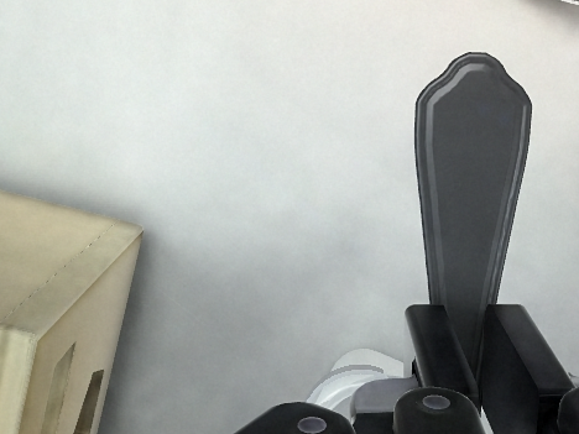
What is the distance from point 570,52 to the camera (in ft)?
1.084

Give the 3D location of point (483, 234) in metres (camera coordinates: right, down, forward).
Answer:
(0.038, 0.003, 0.166)

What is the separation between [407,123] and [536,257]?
0.248ft

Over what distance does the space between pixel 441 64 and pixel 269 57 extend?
66 mm

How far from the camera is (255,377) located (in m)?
0.355

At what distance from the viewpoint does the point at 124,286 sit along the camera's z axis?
0.329 meters

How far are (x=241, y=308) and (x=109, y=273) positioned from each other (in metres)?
0.076

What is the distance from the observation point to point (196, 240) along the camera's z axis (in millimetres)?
345

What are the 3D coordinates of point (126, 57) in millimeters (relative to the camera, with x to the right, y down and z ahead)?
(-61, -60, 333)

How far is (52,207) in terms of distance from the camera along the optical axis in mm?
335

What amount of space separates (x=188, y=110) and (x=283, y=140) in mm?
38

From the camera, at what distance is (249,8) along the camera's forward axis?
0.330 m

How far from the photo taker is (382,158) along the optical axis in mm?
338

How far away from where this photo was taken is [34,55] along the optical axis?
334 mm

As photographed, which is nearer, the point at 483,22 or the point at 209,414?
the point at 483,22

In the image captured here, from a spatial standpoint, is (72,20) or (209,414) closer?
(72,20)
